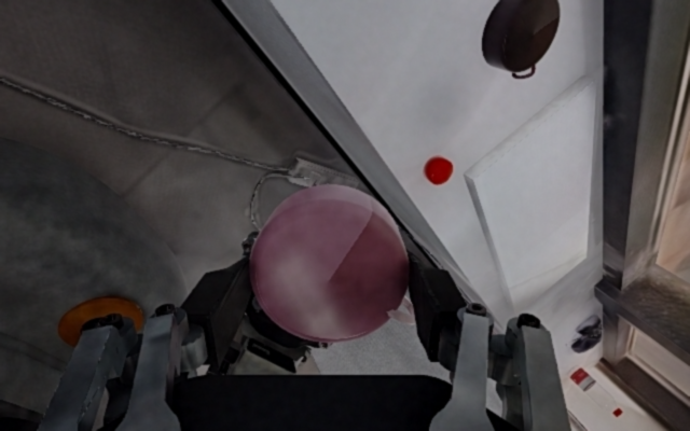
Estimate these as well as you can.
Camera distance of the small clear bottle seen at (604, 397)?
Approx. 1311 mm

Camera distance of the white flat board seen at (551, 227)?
Approx. 580 mm

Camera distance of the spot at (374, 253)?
Approx. 136 mm

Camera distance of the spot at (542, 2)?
Approx. 307 mm

